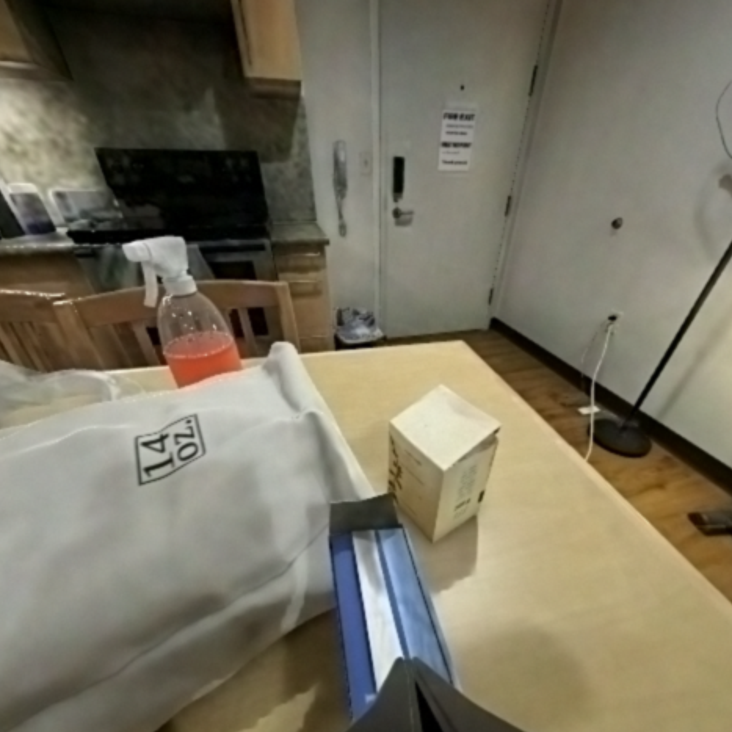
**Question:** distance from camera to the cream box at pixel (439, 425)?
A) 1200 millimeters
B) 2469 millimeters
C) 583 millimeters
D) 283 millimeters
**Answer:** D)

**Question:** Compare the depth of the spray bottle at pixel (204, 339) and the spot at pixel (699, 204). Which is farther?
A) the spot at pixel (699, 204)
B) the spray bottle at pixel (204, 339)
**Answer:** A)

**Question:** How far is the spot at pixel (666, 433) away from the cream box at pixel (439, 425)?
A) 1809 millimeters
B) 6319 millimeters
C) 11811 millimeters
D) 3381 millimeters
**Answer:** A)

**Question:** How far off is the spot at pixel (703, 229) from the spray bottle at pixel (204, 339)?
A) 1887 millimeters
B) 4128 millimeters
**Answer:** A)

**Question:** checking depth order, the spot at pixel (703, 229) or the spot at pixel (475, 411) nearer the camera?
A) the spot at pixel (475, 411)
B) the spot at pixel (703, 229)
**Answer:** A)

